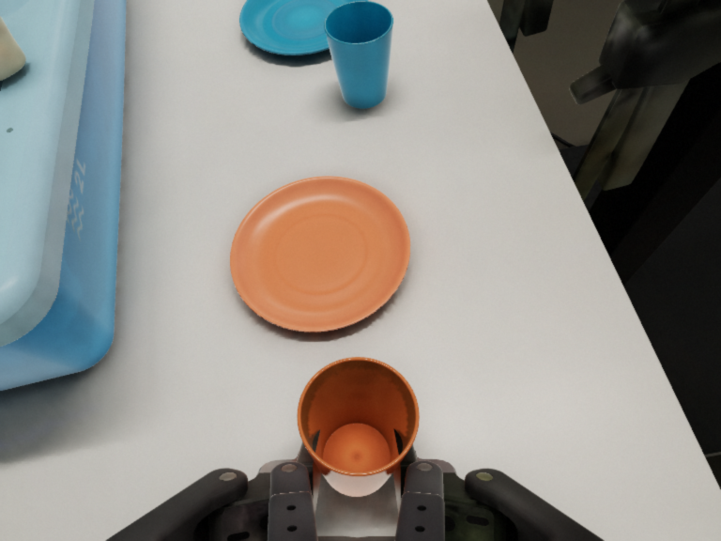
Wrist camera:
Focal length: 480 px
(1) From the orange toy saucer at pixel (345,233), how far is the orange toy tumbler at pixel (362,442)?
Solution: roughly 11.5 cm
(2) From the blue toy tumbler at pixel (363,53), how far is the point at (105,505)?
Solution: roughly 26.6 cm
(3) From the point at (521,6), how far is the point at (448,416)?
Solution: roughly 38.3 cm
